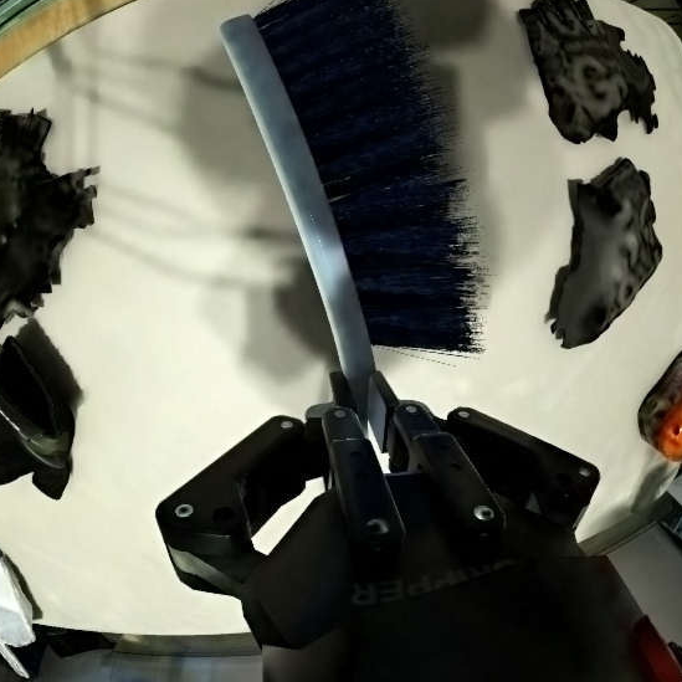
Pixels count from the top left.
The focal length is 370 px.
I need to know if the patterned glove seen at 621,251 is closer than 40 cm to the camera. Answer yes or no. yes
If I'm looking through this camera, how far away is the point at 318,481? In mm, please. 270 mm
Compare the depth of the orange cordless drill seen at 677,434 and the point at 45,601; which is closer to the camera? the orange cordless drill seen at 677,434
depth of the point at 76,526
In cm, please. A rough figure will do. 26 cm
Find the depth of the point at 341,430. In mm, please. 114 mm
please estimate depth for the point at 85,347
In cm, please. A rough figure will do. 21 cm
